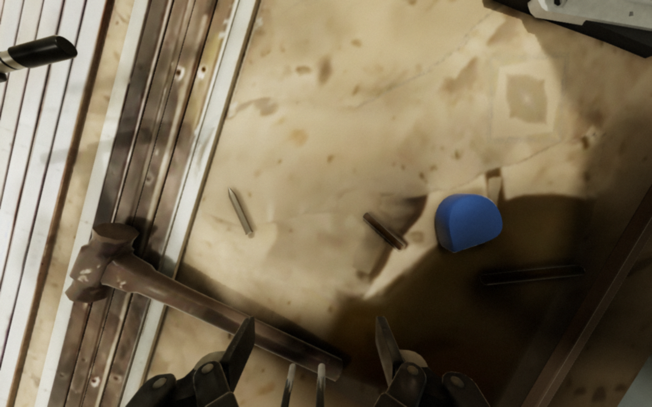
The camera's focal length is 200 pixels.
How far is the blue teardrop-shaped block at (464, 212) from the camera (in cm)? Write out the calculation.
True size ≈ 6.1 cm
Opposite edges: (458, 193), (476, 245)
Size in the image = √((476 − 458)² + (245 − 193)²) = 55 px
Distance from the camera = focal length × true size / size in the image = 200 × 6.1 / 55 = 22.2 cm
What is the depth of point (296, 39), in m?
0.239
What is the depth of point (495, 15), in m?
0.232
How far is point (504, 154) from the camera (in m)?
0.245
